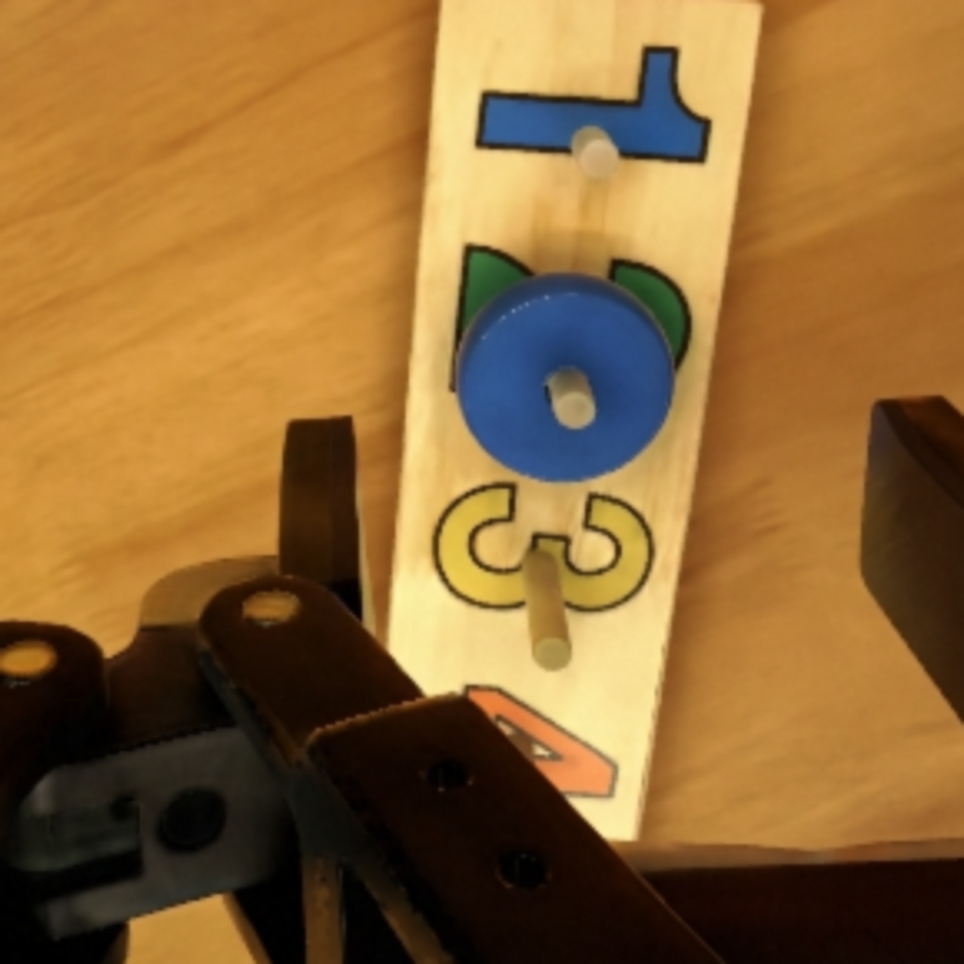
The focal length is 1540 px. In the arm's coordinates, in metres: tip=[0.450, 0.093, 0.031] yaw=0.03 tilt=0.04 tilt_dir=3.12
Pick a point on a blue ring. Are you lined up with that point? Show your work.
Blue ring: at (530, 357)
Spot straight below the gripper: (518, 212)
Error right in the picture ≈ 0.001 m
Error up in the picture ≈ -0.023 m
Picture right, in the arm's axes = (cos(yaw), sin(yaw)) = (cos(0.03), sin(0.03)) = (1.000, 0.030)
Picture up, in the arm's axes = (-sin(yaw), cos(yaw)) = (-0.030, 1.000)
Move = error right · picture right + error up · picture up = 0.001 · (1.000, 0.030) + (-0.023) · (-0.030, 1.000) = (0.002, -0.023) m
New position = tip + move = (0.450, 0.093) + (0.002, -0.023) = (0.452, 0.070) m
Distance to move = √(0.002² + (-0.023)²) = 0.023 m
Lined up (within 0.02 m)? 0.023 ≥ 0.02, so no
